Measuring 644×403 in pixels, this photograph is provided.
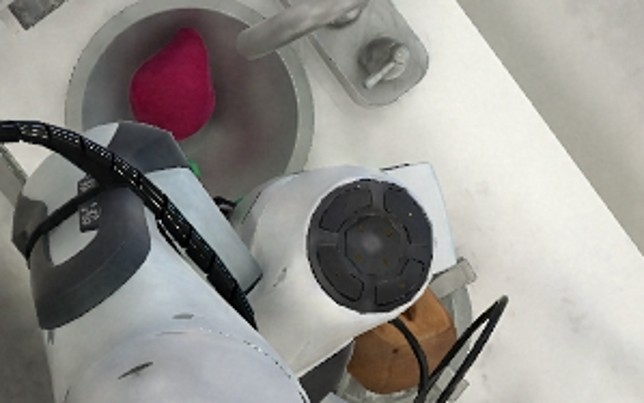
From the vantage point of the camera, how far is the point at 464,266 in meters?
1.566

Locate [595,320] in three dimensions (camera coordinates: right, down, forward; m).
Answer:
(0.186, 0.081, 1.613)

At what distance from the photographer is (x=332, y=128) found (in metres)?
1.575

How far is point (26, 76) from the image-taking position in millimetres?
1530

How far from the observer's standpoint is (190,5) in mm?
1551

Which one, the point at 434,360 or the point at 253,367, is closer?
the point at 253,367

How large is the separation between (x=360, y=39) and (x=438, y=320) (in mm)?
196

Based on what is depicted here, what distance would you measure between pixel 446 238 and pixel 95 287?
0.370 metres

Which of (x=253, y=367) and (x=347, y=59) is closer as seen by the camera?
(x=253, y=367)

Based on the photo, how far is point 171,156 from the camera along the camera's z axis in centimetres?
121.0

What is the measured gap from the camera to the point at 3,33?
1527mm

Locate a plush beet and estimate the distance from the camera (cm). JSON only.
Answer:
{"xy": [182, 63], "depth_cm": 156.1}

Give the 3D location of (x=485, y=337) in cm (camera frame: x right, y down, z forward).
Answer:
(8.9, 7.4, 129.4)

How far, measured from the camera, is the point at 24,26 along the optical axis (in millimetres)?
1393

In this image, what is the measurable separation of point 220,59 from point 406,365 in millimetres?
256

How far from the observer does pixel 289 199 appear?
1.218m

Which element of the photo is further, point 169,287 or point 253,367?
point 169,287

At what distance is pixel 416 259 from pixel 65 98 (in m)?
0.416
